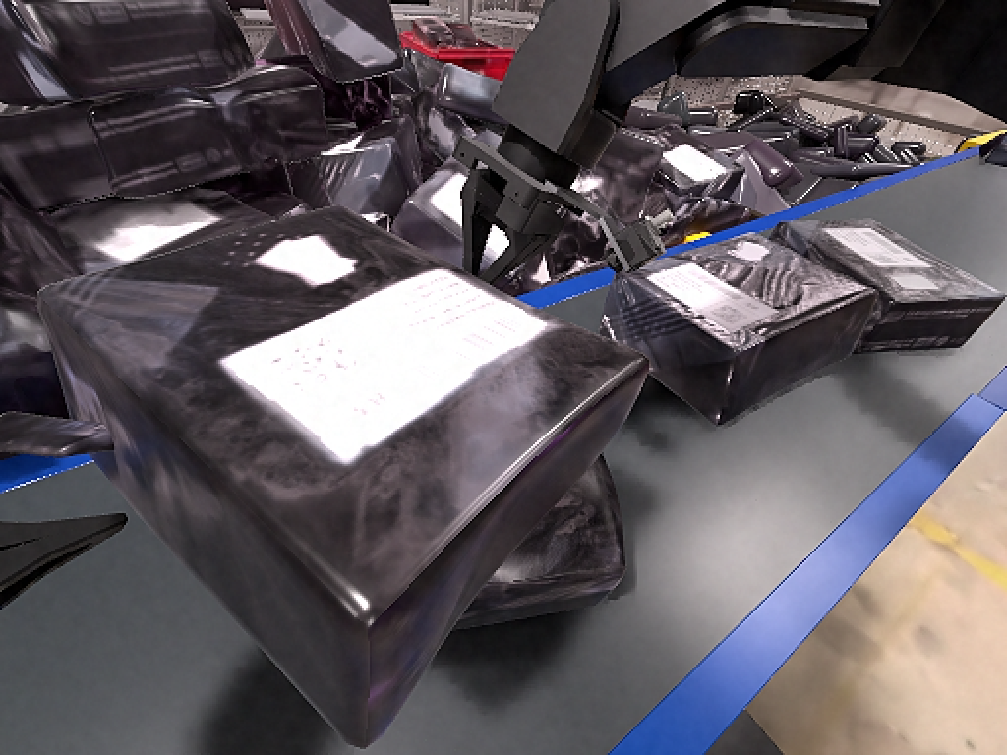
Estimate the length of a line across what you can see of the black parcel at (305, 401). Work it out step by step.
Actual size ≈ 29.7 cm
Edge pixels: (126, 263), (507, 557)
Size in the image = √((507 − 126)² + (557 − 263)²) = 481 px
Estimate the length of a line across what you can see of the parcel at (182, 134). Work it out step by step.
Actual size ≈ 31.9 cm
Edge pixels: (100, 151), (324, 107)
Size in the image = √((324 − 100)² + (151 − 107)²) = 228 px
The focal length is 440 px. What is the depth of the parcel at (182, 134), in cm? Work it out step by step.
Depth = focal length × actual size / size in the image = 440 × 31.9 / 228 = 61.6 cm
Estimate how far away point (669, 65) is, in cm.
26.2
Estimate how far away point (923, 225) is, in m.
1.174
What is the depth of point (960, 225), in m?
1.192
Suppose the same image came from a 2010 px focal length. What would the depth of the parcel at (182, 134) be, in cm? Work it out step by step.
Depth = focal length × actual size / size in the image = 2010 × 31.9 / 228 = 281.2 cm
